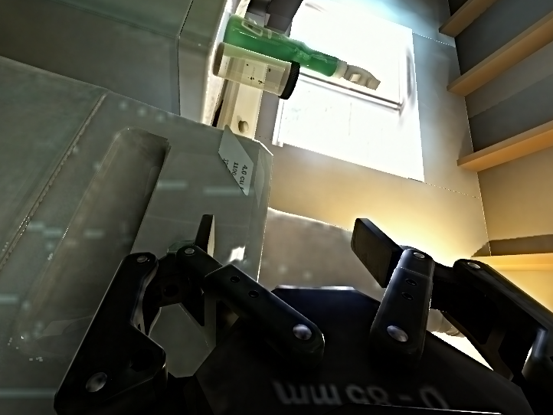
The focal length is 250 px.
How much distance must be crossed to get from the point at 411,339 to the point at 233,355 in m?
0.05

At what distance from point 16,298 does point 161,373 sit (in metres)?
0.13

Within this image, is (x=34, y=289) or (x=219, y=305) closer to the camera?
(x=219, y=305)

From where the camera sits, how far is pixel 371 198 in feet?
4.88

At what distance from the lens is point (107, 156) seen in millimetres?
164

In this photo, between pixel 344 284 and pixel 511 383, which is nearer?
pixel 511 383

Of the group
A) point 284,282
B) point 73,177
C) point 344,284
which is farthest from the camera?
point 344,284

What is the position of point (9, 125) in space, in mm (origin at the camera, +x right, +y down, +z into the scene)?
(-183, -57, 139)

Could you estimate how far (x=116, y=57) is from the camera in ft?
0.86

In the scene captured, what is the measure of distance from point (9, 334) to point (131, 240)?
7.7 centimetres

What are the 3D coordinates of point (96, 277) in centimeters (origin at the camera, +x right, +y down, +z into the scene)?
(-11.9, 4.5, 15.3)

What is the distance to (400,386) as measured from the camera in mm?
72

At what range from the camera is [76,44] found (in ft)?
0.81

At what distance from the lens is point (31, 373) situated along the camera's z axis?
0.393 feet

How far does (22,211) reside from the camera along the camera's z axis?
0.13 meters

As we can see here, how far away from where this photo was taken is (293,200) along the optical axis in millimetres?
1322

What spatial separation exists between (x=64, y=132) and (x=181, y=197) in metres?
0.10
